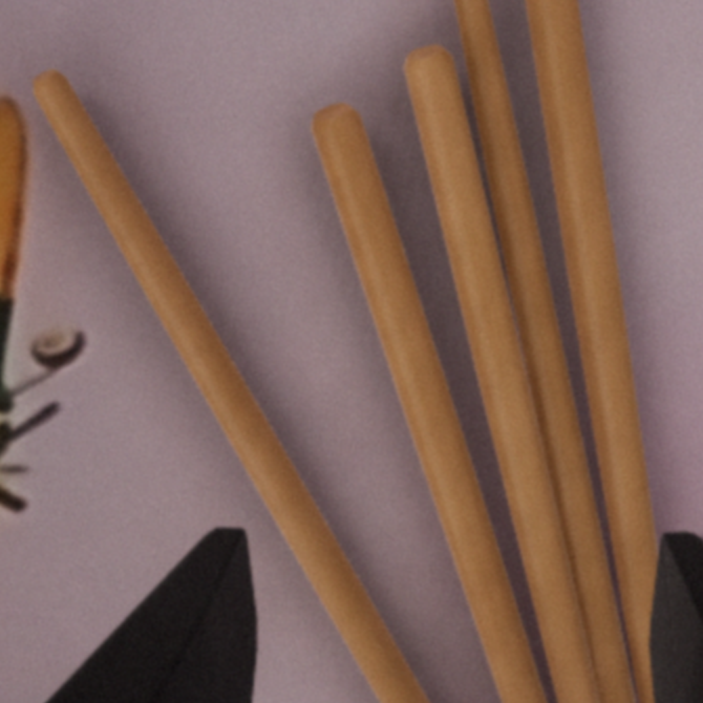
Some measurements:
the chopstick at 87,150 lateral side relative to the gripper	Left
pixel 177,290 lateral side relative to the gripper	Left
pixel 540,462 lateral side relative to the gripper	Right
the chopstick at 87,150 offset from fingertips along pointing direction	4.2 centimetres
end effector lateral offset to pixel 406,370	0.6 centimetres left
